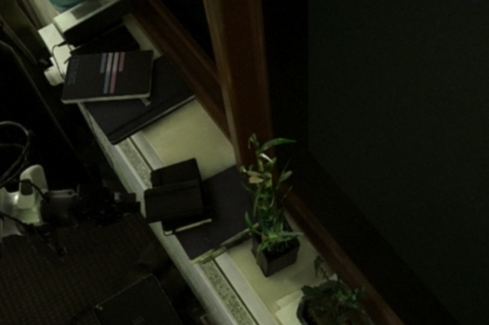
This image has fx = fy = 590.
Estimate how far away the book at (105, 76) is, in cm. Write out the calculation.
True size ~ 19.6 cm
Endpoints: (64, 79), (151, 73)
Size in pixels = sqrt((151 - 64)**2 + (79 - 73)**2) = 87 px
Distance = focal length * true size / size in pixels = 590 * 19.6 / 87 = 132.9 cm
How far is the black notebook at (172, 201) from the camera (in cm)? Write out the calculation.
True size ~ 10.7 cm
Endpoints: (145, 207), (201, 195)
Size in pixels = sqrt((201 - 145)**2 + (207 - 195)**2) = 57 px
Distance = focal length * true size / size in pixels = 590 * 10.7 / 57 = 110.8 cm
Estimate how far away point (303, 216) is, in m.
1.073
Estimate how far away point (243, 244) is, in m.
1.086
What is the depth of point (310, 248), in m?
1.066
